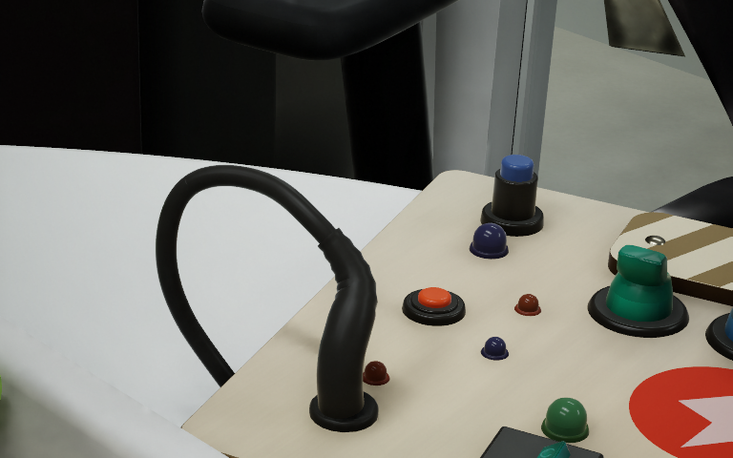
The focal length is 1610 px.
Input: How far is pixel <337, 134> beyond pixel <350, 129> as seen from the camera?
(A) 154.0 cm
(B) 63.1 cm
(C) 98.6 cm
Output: (B) 63.1 cm
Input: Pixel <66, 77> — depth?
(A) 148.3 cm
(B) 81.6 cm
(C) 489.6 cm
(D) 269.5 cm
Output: (A) 148.3 cm
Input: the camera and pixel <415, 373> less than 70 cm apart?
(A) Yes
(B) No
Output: (A) Yes
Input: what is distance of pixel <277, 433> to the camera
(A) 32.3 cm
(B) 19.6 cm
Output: (A) 32.3 cm
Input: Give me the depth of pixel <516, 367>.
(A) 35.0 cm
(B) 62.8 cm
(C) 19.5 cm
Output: (A) 35.0 cm
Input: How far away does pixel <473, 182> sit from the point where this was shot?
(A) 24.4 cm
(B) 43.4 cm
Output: (B) 43.4 cm
